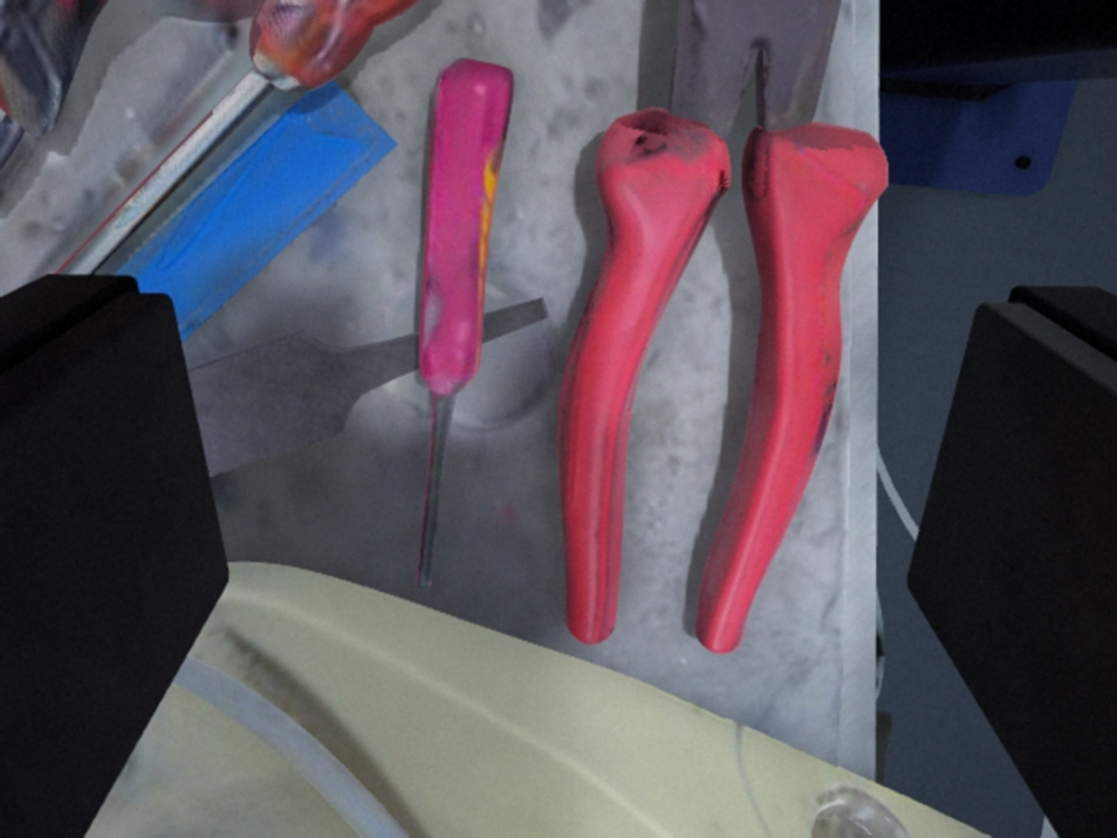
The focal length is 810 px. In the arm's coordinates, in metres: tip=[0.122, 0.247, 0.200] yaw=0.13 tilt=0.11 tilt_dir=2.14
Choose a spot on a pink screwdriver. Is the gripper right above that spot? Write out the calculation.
Pink screwdriver: at (452, 170)
Where the gripper would land: (586, 219)
Offset right in the picture ≈ -0.030 m
Offset up in the picture ≈ 0.012 m
Picture right, in the arm's axes = (cos(yaw), sin(yaw)) = (cos(0.13), sin(0.13)) = (0.992, 0.130)
Picture up, in the arm's axes = (-sin(yaw), cos(yaw)) = (-0.130, 0.992)
Move = offset right × picture right + offset up × picture up = -0.030 × (0.992, 0.130) + 0.012 × (-0.130, 0.992) = (-0.031, 0.008) m
Target = tip + move = (0.122, 0.247) + (-0.031, 0.008) = (0.091, 0.255) m
Length of the move = √((-0.031)² + 0.008²) = 0.032 m
Lined up (within 0.02 m)? 0.032 ≥ 0.02, so no
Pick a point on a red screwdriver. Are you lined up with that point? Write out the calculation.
Red screwdriver: at (311, 53)
Where the gripper would land: (586, 219)
Offset right in the picture ≈ -0.055 m
Offset up in the picture ≈ 0.034 m
Picture right, in the arm's axes = (cos(yaw), sin(yaw)) = (cos(0.13), sin(0.13)) = (0.992, 0.130)
Picture up, in the arm's axes = (-sin(yaw), cos(yaw)) = (-0.130, 0.992)
Move = offset right × picture right + offset up × picture up = -0.055 × (0.992, 0.130) + 0.034 × (-0.130, 0.992) = (-0.059, 0.027) m
Target = tip + move = (0.122, 0.247) + (-0.059, 0.027) = (0.063, 0.274) m
Length of the move = √((-0.059)² + 0.027²) = 0.065 m
Lined up (within 0.02 m)? 0.065 ≥ 0.02, so no
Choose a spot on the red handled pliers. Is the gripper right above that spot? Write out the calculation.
Red handled pliers: at (826, 184)
Where the gripper would land: (586, 219)
Offset right in the picture ≈ 0.048 m
Offset up in the picture ≈ 0.012 m
Picture right, in the arm's axes = (cos(yaw), sin(yaw)) = (cos(0.13), sin(0.13)) = (0.992, 0.130)
Picture up, in the arm's axes = (-sin(yaw), cos(yaw)) = (-0.130, 0.992)
Move = offset right × picture right + offset up × picture up = 0.048 × (0.992, 0.130) + 0.012 × (-0.130, 0.992) = (0.046, 0.018) m
Target = tip + move = (0.122, 0.247) + (0.046, 0.018) = (0.168, 0.265) m
Length of the move = √(0.046² + 0.018²) = 0.049 m
Lined up (within 0.02 m)? 0.049 ≥ 0.02, so no
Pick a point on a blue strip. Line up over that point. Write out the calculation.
Blue strip: at (199, 273)
Where the gripper would land: (586, 219)
Offset right in the picture ≈ -0.096 m
Offset up in the picture ≈ -0.015 m
Picture right, in the arm's axes = (cos(yaw), sin(yaw)) = (cos(0.13), sin(0.13)) = (0.992, 0.130)
Picture up, in the arm's axes = (-sin(yaw), cos(yaw)) = (-0.130, 0.992)
Move = offset right × picture right + offset up × picture up = -0.096 × (0.992, 0.130) + (-0.015) × (-0.130, 0.992) = (-0.093, -0.027) m
Target = tip + move = (0.122, 0.247) + (-0.093, -0.027) = (0.029, 0.220) m
Length of the move = √((-0.093)² + (-0.027)²) = 0.097 m
Lined up before the move (within 0.02 m)? 0.097 ≥ 0.02, so no
